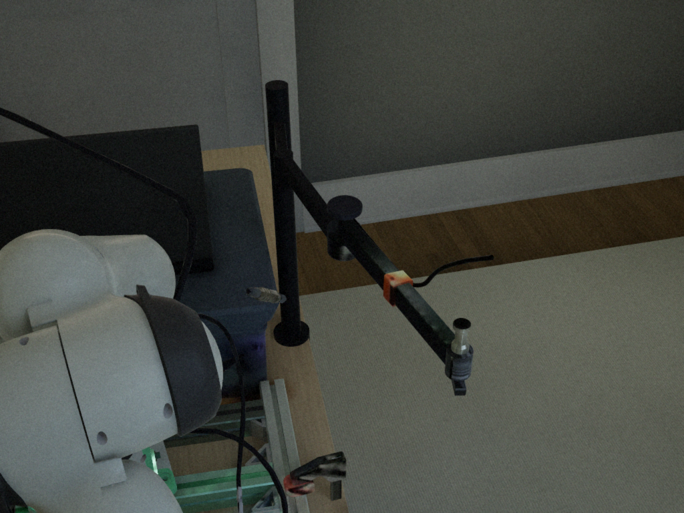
The camera's distance to the point at (575, 490) is greater than its distance to the point at (282, 196) by 0.80 m.
Behind the point at (28, 269), at a greater camera distance, sits the point at (318, 274), by 2.16 m.
From the viewpoint of this photo, the point at (161, 161) is 1.21 m away.
The distance of the point at (282, 196) from the point at (28, 269) is about 0.67 m.
The point at (575, 490) lies at a distance from the point at (318, 274) of about 1.07 m.
From where the picture was taken, the point at (284, 139) is about 1.23 m away.
